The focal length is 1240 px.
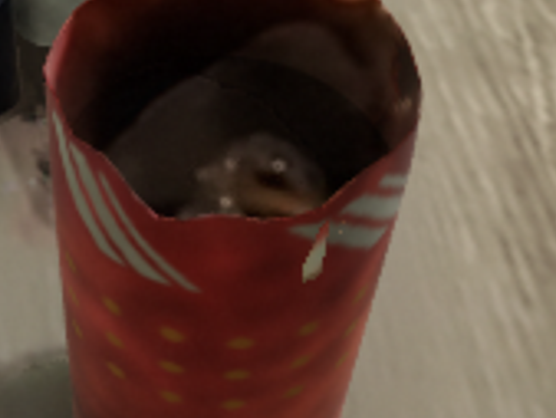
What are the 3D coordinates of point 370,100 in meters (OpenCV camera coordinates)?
(0.016, -0.019, 0.221)

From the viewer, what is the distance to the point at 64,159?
0.190m

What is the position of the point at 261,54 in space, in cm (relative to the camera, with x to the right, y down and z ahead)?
(-0.3, -2.8, 23.0)

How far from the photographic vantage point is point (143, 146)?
221 millimetres

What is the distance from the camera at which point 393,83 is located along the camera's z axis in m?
0.209

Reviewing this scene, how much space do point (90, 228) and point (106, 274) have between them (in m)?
0.010

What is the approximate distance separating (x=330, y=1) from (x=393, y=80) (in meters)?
0.018

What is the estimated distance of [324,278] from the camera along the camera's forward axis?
19.5cm

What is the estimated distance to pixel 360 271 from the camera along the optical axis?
20.3 centimetres

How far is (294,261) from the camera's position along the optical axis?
187 mm

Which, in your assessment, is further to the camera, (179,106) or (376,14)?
(179,106)

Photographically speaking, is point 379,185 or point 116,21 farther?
point 116,21

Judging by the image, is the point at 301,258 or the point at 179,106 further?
the point at 179,106

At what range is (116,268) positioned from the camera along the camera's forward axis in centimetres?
19.5

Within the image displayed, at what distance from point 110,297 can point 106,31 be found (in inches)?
1.82

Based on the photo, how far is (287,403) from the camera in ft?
0.749

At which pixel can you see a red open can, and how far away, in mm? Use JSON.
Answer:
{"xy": [245, 235], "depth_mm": 180}
